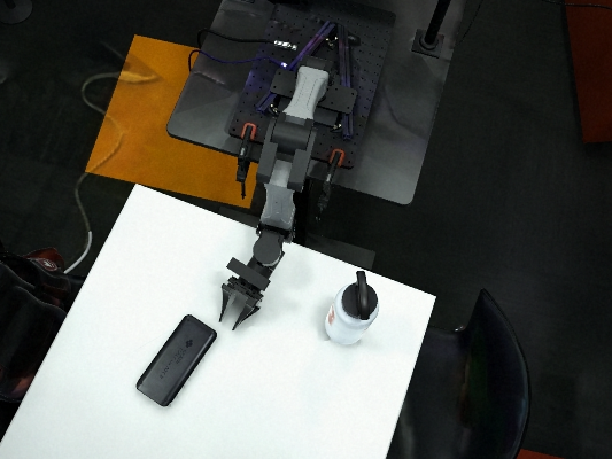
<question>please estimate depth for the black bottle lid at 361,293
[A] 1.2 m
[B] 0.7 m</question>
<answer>[A] 1.2 m</answer>
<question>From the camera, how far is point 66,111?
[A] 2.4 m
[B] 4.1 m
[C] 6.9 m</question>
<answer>[A] 2.4 m</answer>
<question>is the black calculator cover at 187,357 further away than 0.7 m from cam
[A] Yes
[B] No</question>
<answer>[A] Yes</answer>
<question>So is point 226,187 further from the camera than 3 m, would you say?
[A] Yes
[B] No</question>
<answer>[B] No</answer>
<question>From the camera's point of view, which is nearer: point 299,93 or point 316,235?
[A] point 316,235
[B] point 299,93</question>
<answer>[B] point 299,93</answer>
